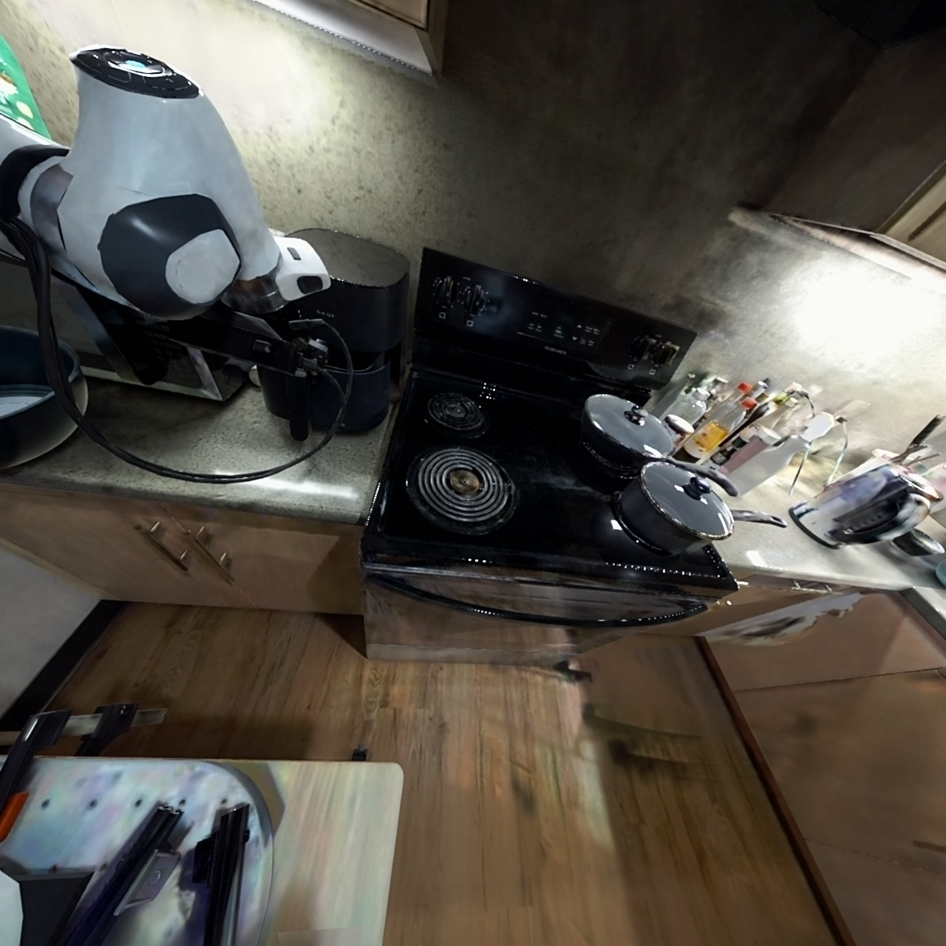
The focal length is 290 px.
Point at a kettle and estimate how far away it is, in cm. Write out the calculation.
Position in the image: (879, 497)
Edges: (854, 477), (882, 540)
Apparent size = √((882 − 854)² + (540 − 477)²) = 69 px
Actual size ≈ 17.9 cm
Depth = focal length × actual size / apparent size = 290 × 17.9 / 69 = 75.2 cm
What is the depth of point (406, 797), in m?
0.904
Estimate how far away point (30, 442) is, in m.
0.415
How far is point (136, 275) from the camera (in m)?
0.219
